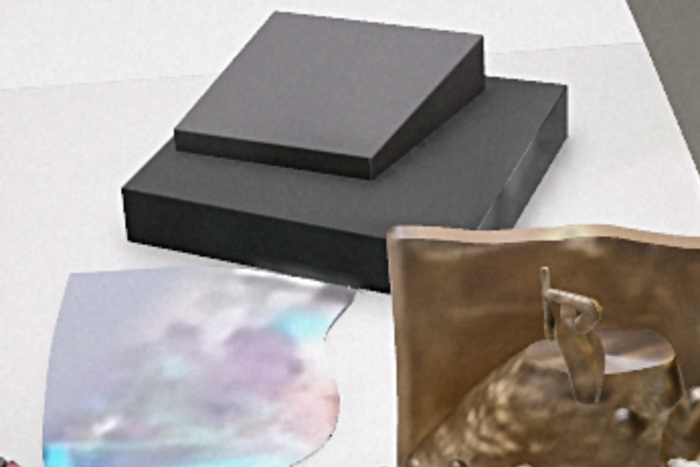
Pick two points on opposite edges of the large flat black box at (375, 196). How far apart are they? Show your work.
Real size: about 62.5 cm
Endpoints: (137, 243), (552, 162)
Apparent size = sqrt((552 - 137)^2 + (243 - 162)^2) = 423 px
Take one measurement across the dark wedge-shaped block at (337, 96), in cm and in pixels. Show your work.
Real size: about 37.1 cm
Endpoints: (213, 82), (459, 111)
Apparent size = sqrt((459 - 213)^2 + (111 - 82)^2) = 248 px
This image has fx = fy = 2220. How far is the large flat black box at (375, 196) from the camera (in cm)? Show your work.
Distance from the camera = focal length * real size / apparent size = 2220 * 62.5 / 423 = 328.0 cm
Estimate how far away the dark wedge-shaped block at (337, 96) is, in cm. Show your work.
Distance from the camera = focal length * real size / apparent size = 2220 * 37.1 / 248 = 332.1 cm
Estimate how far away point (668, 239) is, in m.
2.42
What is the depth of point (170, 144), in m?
3.31
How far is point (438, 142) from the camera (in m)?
3.25
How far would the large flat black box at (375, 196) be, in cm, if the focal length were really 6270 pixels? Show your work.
Distance from the camera = focal length * real size / apparent size = 6270 * 62.5 / 423 = 926.4 cm
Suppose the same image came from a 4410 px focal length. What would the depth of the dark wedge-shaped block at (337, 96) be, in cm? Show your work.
Distance from the camera = focal length * real size / apparent size = 4410 * 37.1 / 248 = 659.7 cm
